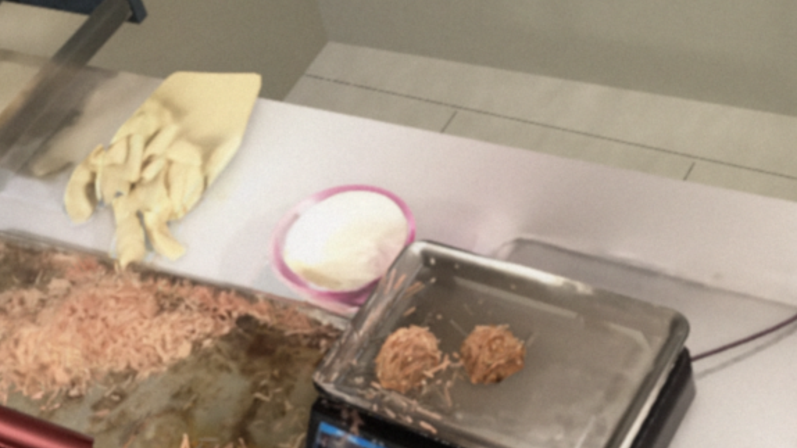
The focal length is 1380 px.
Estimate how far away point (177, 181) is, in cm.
189.2
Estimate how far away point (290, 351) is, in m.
1.662
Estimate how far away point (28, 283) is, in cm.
187.3
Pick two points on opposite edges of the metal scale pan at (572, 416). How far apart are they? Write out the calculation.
Actual size ≈ 33.3 cm
Opposite edges: (363, 302), (648, 409)
Apparent size = √((648 - 363)² + (409 - 302)²) = 304 px
